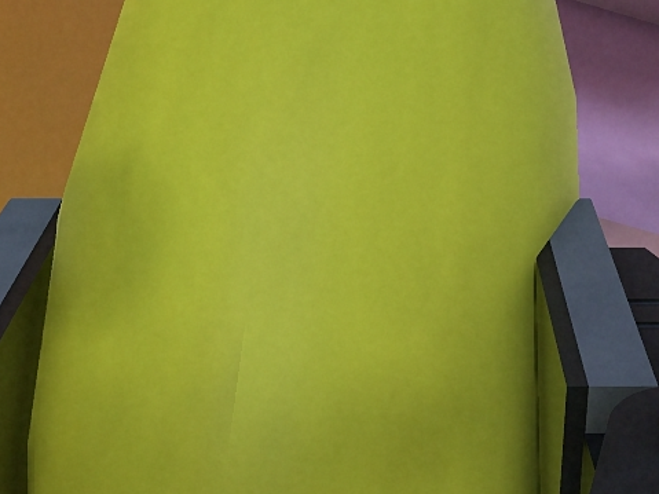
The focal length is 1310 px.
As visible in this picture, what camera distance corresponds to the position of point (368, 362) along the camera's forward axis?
0.100 metres

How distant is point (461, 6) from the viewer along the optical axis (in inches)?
4.57

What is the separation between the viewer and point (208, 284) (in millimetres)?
101

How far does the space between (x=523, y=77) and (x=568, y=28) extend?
0.751 feet

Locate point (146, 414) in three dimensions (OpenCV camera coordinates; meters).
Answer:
(-0.014, 0.013, 0.099)

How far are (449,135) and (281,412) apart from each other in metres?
0.028

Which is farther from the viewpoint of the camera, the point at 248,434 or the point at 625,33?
the point at 625,33

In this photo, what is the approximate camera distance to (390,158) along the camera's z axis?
0.348ft

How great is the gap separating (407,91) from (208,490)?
37 mm

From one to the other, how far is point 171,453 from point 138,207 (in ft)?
0.067

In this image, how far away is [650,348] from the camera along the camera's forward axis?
106 mm

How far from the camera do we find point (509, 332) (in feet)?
0.353

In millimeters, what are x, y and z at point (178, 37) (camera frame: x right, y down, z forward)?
(-13, -18, 112)

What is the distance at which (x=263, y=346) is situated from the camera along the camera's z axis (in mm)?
99

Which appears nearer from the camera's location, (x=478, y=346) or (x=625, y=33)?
(x=478, y=346)

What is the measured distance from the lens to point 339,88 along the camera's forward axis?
10.8cm

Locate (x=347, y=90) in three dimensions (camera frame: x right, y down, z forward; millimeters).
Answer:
(1, -13, 108)

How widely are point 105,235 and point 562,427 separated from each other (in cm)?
4.0

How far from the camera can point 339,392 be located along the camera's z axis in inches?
3.90

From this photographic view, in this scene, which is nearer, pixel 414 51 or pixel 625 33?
pixel 414 51
